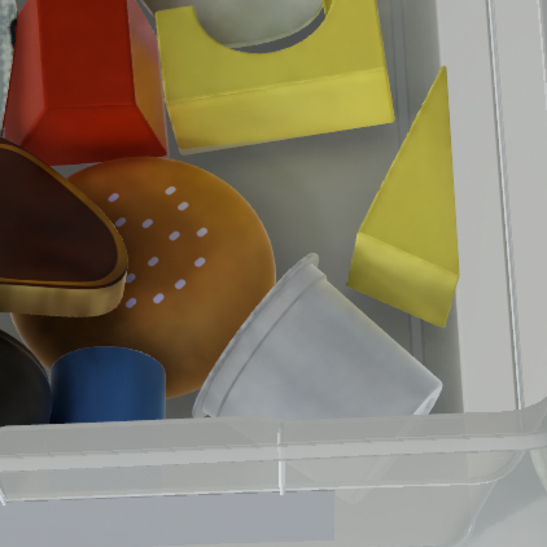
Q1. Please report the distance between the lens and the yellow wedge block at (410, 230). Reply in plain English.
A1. Along the camera's viewing axis, the yellow wedge block at (410, 230) is 77.2cm out.

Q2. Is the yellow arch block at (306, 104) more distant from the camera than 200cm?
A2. no

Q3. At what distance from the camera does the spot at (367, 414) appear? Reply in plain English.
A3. The range from the camera to the spot at (367, 414) is 74.6cm.

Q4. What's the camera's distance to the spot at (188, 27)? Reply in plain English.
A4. The depth of the spot at (188, 27) is 81.2cm.

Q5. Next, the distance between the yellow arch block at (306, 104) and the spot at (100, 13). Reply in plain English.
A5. The distance from the yellow arch block at (306, 104) to the spot at (100, 13) is 5.8cm.

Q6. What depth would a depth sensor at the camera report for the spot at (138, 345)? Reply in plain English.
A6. Along the camera's viewing axis, the spot at (138, 345) is 78.3cm out.

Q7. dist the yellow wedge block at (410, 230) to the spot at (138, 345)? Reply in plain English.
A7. Taking depth into account, the yellow wedge block at (410, 230) and the spot at (138, 345) are 7.4cm apart.

